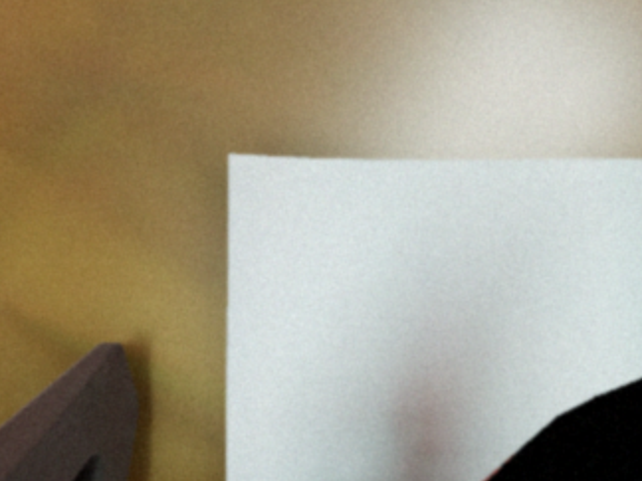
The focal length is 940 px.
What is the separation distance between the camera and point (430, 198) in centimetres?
14.6

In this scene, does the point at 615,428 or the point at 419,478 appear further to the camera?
the point at 419,478

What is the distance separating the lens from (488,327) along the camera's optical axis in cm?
14.4

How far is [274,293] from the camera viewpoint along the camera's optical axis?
0.14m

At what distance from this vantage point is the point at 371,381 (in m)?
0.14

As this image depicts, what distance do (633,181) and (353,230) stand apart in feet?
0.15

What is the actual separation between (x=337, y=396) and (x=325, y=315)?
1.2cm

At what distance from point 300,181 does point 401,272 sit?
21 millimetres

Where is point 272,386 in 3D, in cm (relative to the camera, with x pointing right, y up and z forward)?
(-0.7, -2.2, 14.3)

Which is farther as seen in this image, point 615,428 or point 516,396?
point 516,396

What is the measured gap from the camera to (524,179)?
0.14 meters

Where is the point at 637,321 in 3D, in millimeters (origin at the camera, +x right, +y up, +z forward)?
(49, -13, 141)

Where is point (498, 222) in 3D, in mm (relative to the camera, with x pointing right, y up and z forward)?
(28, 3, 145)

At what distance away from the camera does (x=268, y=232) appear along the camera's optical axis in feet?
0.47

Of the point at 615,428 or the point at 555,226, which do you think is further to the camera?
the point at 555,226

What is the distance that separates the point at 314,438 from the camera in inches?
5.67

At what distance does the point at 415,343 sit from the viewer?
145 millimetres

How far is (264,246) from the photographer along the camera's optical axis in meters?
0.14

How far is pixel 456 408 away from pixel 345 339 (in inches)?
0.79

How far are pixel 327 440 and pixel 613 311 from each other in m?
0.05

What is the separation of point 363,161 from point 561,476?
12.8 cm
